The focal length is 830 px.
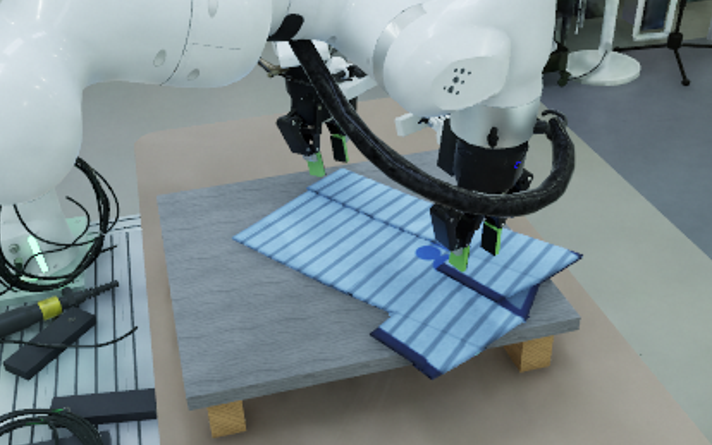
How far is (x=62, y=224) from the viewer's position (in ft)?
4.842

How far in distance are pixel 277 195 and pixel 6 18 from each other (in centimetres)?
69.5

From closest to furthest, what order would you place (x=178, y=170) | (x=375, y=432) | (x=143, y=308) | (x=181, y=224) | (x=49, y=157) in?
(x=49, y=157) → (x=375, y=432) → (x=181, y=224) → (x=143, y=308) → (x=178, y=170)

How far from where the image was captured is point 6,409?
1209mm

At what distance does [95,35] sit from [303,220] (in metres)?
0.629

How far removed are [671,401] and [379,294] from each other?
0.365 metres

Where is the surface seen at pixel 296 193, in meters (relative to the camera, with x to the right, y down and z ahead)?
(-0.089, -0.043, 1.245)

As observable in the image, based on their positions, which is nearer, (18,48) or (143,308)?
(18,48)

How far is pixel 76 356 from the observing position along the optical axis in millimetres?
1306

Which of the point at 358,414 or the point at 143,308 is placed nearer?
the point at 358,414

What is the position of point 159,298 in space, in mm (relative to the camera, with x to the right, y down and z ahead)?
(-283, 109, 1187)

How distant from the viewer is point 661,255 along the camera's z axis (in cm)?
277.4

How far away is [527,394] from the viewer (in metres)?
1.008

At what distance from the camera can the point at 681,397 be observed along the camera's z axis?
223.1 cm

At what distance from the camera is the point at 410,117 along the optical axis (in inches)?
37.26

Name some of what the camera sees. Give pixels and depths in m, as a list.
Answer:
- black bar (140, 406): 1.184 m
- board (233, 315): 1.007 m

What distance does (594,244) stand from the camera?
2.834m

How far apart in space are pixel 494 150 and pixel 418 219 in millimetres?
303
